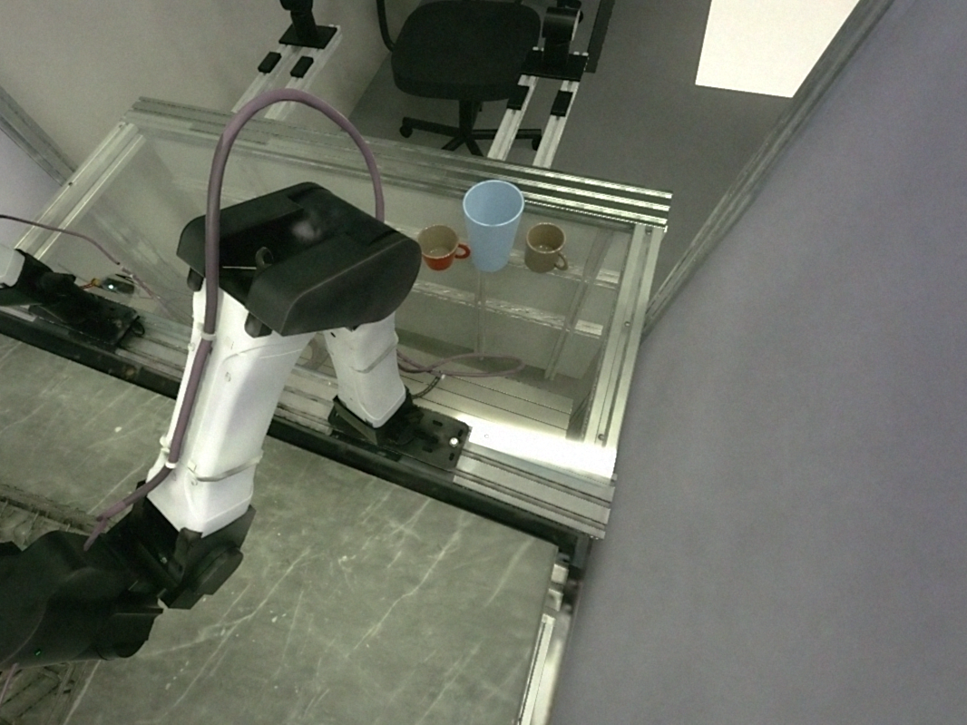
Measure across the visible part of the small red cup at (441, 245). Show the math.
Actual size ≈ 7.3 cm
Opposite edges: (430, 225), (451, 263)
Apparent size = sqrt((451 - 430)^2 + (263 - 225)^2) = 43 px
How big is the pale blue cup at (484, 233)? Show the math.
Actual size ≈ 13.9 cm
Opposite edges: (475, 266), (500, 180)
Apparent size = sqrt((500 - 475)^2 + (266 - 180)^2) = 90 px
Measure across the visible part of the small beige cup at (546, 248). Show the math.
Actual size ≈ 7.9 cm
Opposite edges: (546, 222), (546, 272)
Apparent size = 272 - 222 = 50 px
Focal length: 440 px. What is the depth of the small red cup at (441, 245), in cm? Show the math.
Depth = focal length * actual size / apparent size = 440 * 7.3 / 43 = 74.7 cm
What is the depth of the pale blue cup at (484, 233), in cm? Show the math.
Depth = focal length * actual size / apparent size = 440 * 13.9 / 90 = 68.0 cm
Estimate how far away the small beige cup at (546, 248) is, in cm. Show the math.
Depth = focal length * actual size / apparent size = 440 * 7.9 / 50 = 69.5 cm
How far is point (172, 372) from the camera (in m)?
0.738
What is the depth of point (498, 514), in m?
0.609
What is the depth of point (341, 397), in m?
0.489
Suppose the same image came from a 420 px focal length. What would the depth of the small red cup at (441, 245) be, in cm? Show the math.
Depth = focal length * actual size / apparent size = 420 * 7.3 / 43 = 71.3 cm
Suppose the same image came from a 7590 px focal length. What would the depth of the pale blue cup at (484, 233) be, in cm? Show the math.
Depth = focal length * actual size / apparent size = 7590 * 13.9 / 90 = 1172.2 cm
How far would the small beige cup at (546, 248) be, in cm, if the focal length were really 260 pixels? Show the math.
Depth = focal length * actual size / apparent size = 260 * 7.9 / 50 = 41.1 cm
